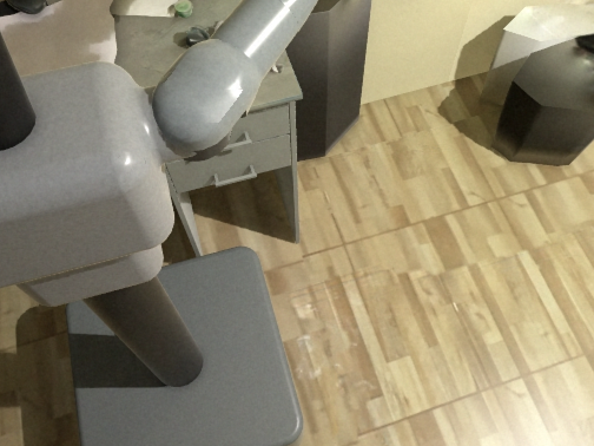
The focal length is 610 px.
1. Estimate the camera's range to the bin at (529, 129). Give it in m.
2.07
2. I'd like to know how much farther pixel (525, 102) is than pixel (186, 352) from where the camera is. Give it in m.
0.46
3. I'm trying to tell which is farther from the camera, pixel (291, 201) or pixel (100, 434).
pixel (291, 201)
